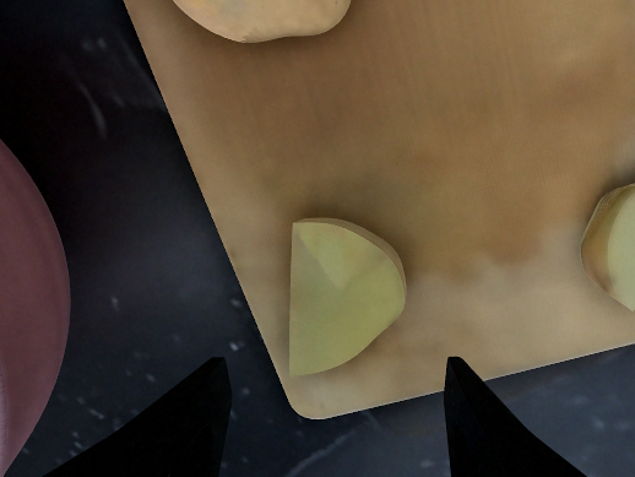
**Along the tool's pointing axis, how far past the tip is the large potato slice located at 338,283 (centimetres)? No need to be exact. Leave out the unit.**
4

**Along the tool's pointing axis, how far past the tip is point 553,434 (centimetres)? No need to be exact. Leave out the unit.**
4

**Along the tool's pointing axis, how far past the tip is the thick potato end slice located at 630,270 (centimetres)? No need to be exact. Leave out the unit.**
4

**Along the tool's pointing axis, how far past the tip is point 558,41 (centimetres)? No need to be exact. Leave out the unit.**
6

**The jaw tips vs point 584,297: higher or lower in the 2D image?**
Lower

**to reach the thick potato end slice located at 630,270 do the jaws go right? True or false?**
True

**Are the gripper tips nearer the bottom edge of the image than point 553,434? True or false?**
False

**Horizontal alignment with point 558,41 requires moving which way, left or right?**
right

